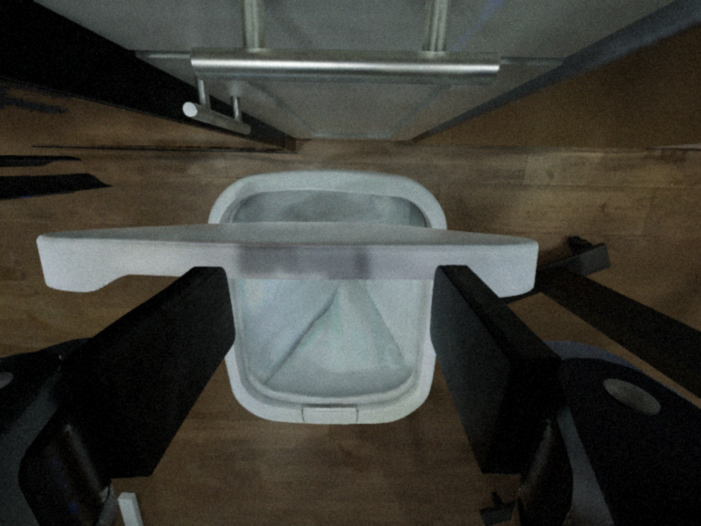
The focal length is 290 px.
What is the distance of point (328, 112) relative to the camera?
436 millimetres

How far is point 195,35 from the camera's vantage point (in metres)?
0.167

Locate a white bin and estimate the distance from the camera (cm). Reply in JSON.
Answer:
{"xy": [320, 338], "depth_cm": 61.6}

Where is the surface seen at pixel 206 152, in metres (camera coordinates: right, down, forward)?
(-0.434, -0.332, 0.880)

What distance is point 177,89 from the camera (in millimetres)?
267

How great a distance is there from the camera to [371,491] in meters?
1.332

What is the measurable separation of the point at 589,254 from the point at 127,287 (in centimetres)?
150.9

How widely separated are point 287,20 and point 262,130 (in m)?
0.403

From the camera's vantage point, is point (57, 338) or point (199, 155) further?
point (57, 338)

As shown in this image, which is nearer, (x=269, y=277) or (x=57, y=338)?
(x=269, y=277)

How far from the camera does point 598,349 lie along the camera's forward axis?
0.044 meters

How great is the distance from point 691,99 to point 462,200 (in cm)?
65.2

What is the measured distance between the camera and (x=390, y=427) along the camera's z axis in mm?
1212

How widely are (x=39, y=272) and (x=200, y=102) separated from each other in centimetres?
123.0

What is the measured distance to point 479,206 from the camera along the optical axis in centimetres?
92.4

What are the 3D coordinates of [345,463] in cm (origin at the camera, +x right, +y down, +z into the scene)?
(-2.2, 87.9, 127.8)

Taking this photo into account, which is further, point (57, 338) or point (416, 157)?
point (57, 338)

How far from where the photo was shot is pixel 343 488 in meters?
1.326
